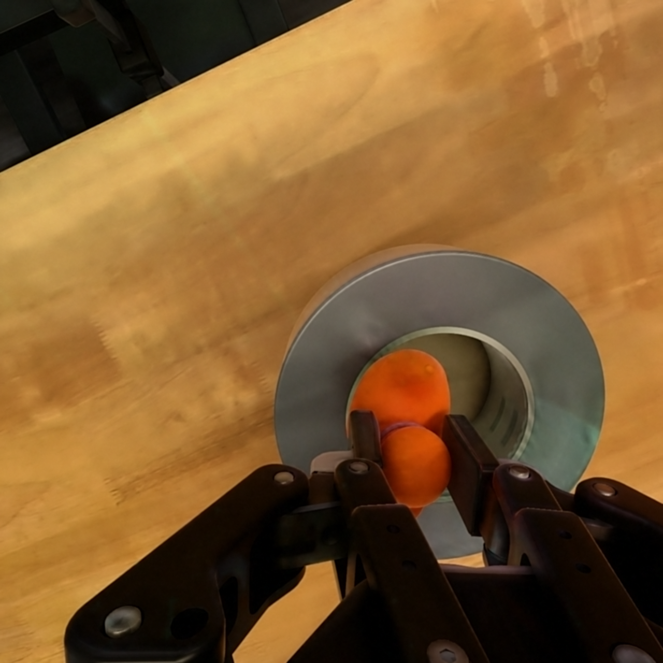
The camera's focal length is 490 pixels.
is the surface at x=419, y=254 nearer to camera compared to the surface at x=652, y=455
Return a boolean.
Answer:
true
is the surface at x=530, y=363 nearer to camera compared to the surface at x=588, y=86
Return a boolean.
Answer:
true
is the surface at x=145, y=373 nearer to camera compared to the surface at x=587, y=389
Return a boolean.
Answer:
false
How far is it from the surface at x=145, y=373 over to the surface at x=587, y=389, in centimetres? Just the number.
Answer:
25.6
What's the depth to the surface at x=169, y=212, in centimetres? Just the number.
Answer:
29.5
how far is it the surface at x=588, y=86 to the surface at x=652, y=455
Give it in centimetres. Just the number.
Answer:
24.7
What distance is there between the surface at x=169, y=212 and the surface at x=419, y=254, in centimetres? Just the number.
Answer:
17.5
